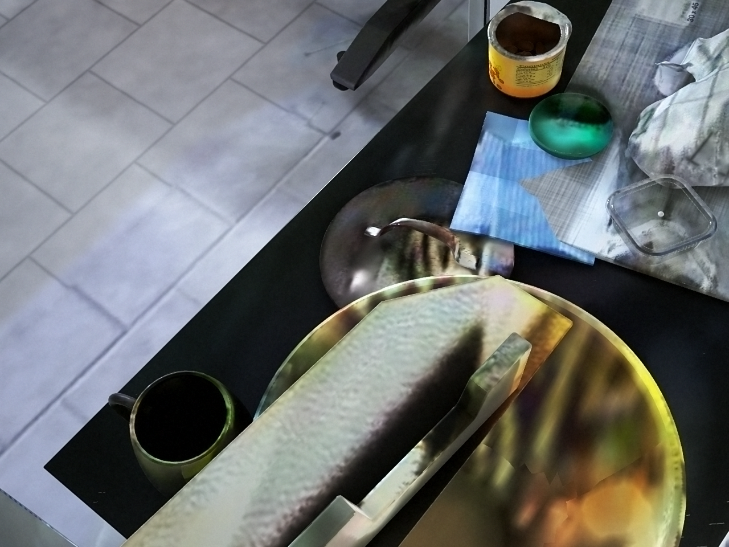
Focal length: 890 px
[request] Next, the distance between the blue cloth at pixel x=514, y=212 and the green oval disc at pixel x=564, y=131. Tell me briefly.
[reply] Roughly 117 millimetres in a straight line.
[request] Next, the distance between point x=700, y=35 and the small clear tub at pixel x=660, y=209. Tell me briefly.
[reply] Roughly 270 millimetres in a straight line.
[request] Next, the distance between point x=688, y=32 and point x=696, y=132. Tell me briefly.
[reply] Roughly 185 millimetres in a straight line.
[request] Next, the distance between point x=26, y=64 and point x=475, y=392. Tell me briefly.
[reply] Roughly 1909 millimetres in a straight line.
[request] Next, the distance between point x=289, y=423 and point x=126, y=320. Tell me briefly.
[reply] Roughly 1194 millimetres in a straight line.
[request] what is distance of the blue cloth at pixel x=514, y=212 to the camera
Tell me briefly.
[reply] Estimated at 876 millimetres.
[request] Give me the depth of the small clear tub at pixel x=660, y=209. Tell me briefly.
[reply] Its depth is about 839 millimetres.
